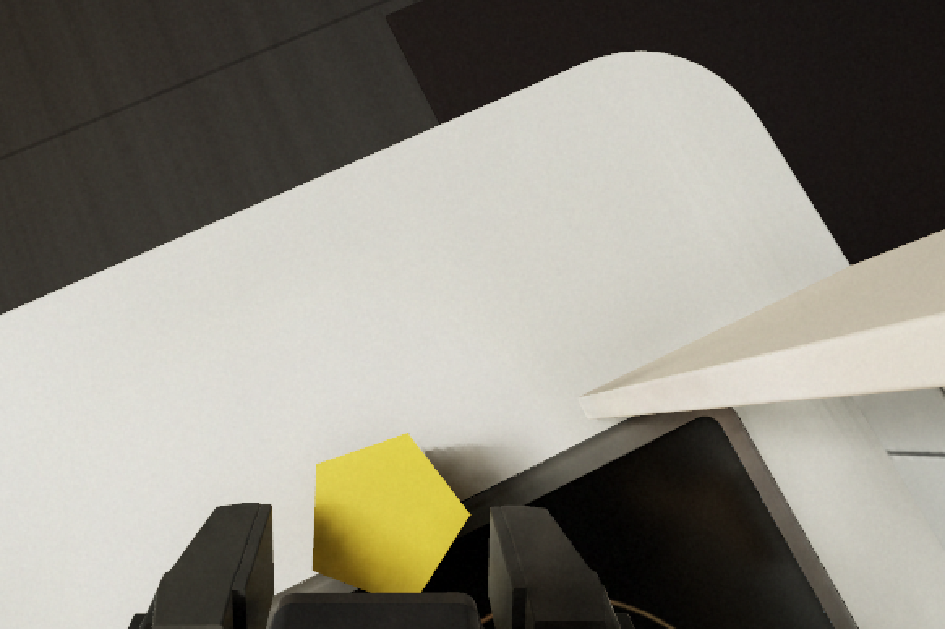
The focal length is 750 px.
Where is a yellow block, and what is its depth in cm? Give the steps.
Position in the image: (388, 509)
Endpoints: (314, 513), (468, 513)
Size in the image = 468 − 314 = 154 px
Physical size ≈ 3.7 cm
Depth = focal length × physical size / size in the image = 750 × 3.7 / 154 = 18.0 cm
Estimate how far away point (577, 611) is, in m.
0.131
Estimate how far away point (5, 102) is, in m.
0.853
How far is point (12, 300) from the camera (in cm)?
80.0
